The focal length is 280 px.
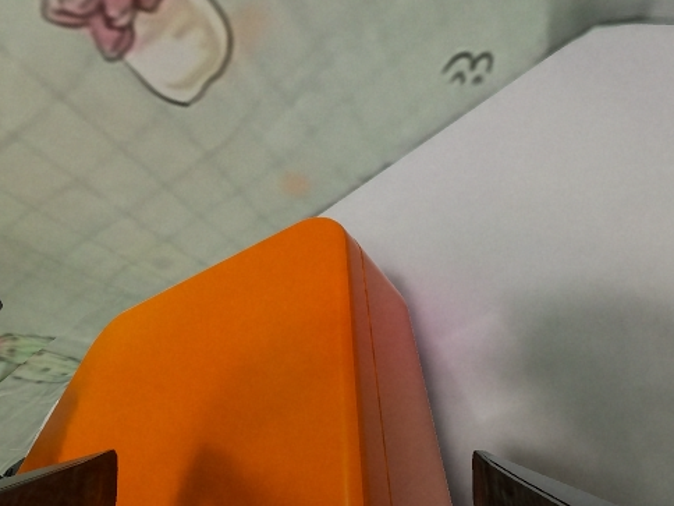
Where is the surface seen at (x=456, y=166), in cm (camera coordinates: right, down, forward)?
(7.7, -5.6, 18.0)

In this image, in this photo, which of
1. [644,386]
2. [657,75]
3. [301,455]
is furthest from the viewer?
[657,75]

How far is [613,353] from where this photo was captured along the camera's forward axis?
0.09m

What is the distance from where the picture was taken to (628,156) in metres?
0.13

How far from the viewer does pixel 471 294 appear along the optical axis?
0.13 metres

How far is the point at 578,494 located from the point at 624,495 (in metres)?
0.06

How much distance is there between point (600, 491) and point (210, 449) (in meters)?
0.11

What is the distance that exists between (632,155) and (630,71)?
6.5 cm

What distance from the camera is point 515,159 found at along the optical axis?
6.22 inches

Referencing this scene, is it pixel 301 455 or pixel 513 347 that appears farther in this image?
pixel 513 347

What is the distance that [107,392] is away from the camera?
12.4 cm

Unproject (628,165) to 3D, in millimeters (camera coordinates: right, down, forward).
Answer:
(129, -39, 124)

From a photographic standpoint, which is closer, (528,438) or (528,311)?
(528,438)

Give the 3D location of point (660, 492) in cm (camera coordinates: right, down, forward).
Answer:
(8.4, 6.2, 7.3)

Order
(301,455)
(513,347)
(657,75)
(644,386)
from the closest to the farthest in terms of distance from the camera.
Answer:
(301,455)
(644,386)
(513,347)
(657,75)

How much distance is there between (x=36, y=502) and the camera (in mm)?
44

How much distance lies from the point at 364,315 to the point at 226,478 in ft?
0.18

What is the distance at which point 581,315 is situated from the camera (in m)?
0.10

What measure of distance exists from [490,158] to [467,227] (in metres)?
0.05

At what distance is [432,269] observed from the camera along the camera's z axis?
0.15 metres

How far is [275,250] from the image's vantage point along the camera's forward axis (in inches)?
4.61

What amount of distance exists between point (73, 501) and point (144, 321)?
0.367 ft

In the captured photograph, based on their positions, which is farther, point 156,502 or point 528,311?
point 528,311
